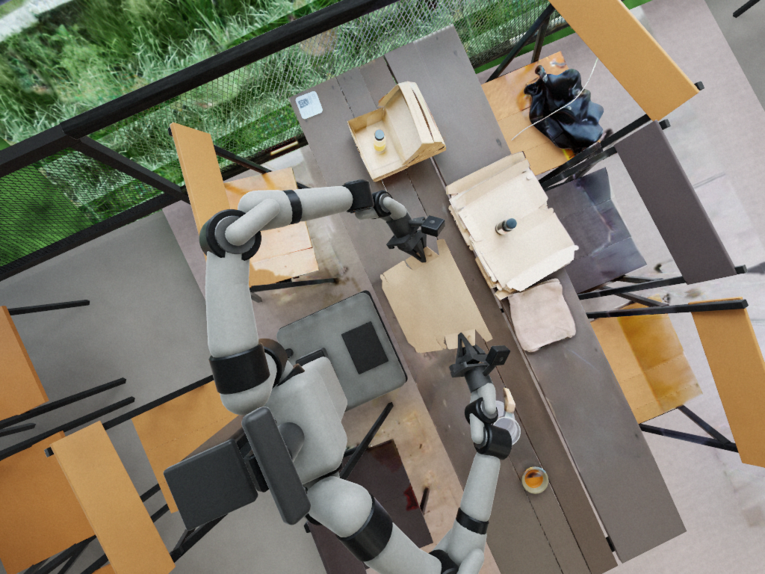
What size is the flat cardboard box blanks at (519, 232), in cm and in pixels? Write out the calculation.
Physical size ≈ 35.2 cm
Opposite edges: (489, 180), (545, 276)
Size in pixels = √((545 - 489)² + (276 - 180)²) = 111 px
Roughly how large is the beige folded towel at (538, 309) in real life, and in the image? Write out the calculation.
Physical size ≈ 18.6 cm
Opposite edges: (530, 287), (550, 343)
Size in pixels = √((550 - 530)² + (343 - 287)²) = 59 px
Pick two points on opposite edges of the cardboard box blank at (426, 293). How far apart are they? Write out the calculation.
Physical size ≈ 26.6 cm
Opposite edges: (409, 257), (454, 348)
Size in pixels = √((454 - 409)² + (348 - 257)²) = 102 px
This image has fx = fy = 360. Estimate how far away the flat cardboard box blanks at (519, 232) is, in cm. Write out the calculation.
Distance = focal length × physical size / size in pixels = 360 × 35.2 / 111 = 114.2 cm
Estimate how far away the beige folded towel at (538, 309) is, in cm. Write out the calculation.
Distance = focal length × physical size / size in pixels = 360 × 18.6 / 59 = 113.5 cm
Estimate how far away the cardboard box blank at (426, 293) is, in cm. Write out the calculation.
Distance = focal length × physical size / size in pixels = 360 × 26.6 / 102 = 93.9 cm
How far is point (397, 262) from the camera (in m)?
1.17
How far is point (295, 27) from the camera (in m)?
1.06
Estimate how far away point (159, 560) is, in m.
1.04
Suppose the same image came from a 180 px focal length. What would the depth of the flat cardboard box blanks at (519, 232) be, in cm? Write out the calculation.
Distance = focal length × physical size / size in pixels = 180 × 35.2 / 111 = 57.1 cm
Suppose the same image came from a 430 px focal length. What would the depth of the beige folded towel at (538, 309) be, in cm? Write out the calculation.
Distance = focal length × physical size / size in pixels = 430 × 18.6 / 59 = 135.6 cm
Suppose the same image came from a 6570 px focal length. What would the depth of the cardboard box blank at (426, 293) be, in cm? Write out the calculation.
Distance = focal length × physical size / size in pixels = 6570 × 26.6 / 102 = 1713.4 cm
